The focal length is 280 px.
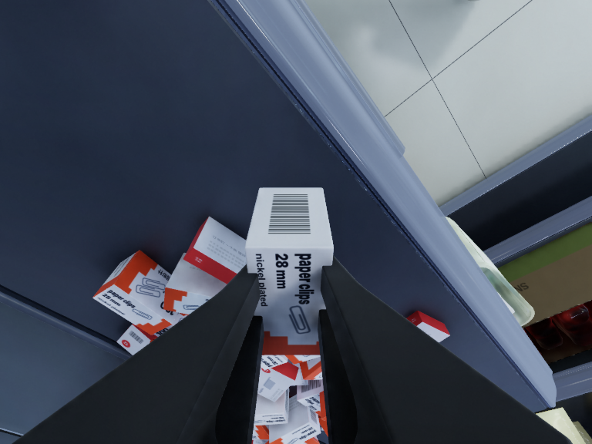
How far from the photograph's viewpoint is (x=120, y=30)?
0.14 m

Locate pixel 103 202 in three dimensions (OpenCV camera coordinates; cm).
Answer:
(-13.4, -1.4, 19.2)

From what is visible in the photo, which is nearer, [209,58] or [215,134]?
[209,58]

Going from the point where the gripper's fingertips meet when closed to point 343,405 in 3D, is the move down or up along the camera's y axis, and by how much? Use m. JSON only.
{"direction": "down", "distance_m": 0.034}

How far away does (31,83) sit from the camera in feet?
0.49

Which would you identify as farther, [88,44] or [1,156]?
[1,156]

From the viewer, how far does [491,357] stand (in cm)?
29.3

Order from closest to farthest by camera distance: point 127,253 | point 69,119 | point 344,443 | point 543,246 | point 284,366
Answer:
1. point 344,443
2. point 69,119
3. point 127,253
4. point 284,366
5. point 543,246

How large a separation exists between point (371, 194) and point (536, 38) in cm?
116.5

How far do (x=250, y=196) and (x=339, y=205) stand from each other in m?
0.06

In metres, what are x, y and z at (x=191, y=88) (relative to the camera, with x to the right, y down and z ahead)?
(-0.058, -0.074, 0.152)

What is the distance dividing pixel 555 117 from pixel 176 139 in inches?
54.78

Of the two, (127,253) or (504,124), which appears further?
(504,124)

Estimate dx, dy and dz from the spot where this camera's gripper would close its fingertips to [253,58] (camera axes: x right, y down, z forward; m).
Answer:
(-0.021, -0.100, 0.040)

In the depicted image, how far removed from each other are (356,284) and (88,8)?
0.18 metres

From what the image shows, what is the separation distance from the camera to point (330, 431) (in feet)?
0.24

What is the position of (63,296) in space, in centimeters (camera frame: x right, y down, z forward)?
(-20.7, 6.6, 24.6)

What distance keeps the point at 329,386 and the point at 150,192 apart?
16.9 centimetres

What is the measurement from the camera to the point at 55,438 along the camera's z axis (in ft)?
0.10

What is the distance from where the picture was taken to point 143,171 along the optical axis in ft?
0.59

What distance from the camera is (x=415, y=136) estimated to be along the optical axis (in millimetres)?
1069

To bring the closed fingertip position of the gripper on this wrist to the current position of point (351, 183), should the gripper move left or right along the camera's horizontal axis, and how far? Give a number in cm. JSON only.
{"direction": "right", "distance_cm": 3.9}

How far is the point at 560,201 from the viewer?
1.10 m

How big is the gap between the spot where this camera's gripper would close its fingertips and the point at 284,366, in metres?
0.20

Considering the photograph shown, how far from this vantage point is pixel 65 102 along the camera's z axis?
15.6cm

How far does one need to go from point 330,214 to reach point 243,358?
0.423 ft

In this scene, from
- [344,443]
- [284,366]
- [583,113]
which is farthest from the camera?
[583,113]
